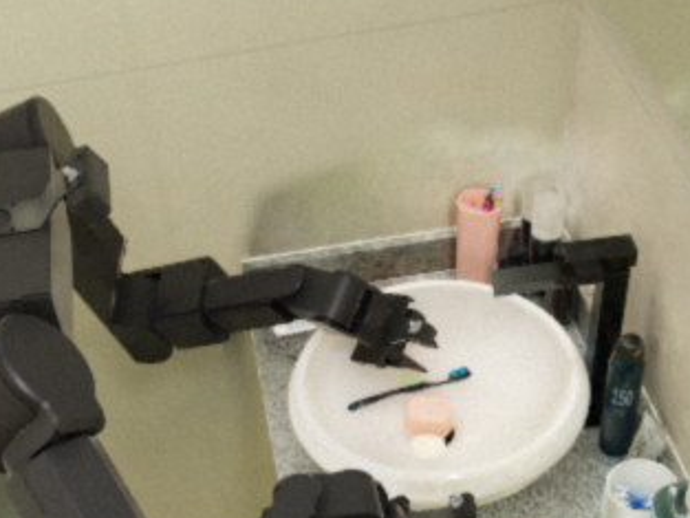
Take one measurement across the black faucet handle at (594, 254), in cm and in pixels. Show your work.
True size ~ 8.2 cm
Endpoints: (567, 258), (637, 249)
Apparent size = sqrt((637 - 567)**2 + (258 - 249)**2) = 71 px
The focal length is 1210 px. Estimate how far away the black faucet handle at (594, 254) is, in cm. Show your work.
Distance = focal length * true size / apparent size = 1210 * 8.2 / 71 = 139.7 cm
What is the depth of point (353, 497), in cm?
124.0
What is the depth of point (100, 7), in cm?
156.7
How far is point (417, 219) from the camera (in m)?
1.85
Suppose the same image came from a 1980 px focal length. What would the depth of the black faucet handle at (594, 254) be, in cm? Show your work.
Distance = focal length * true size / apparent size = 1980 * 8.2 / 71 = 228.7 cm
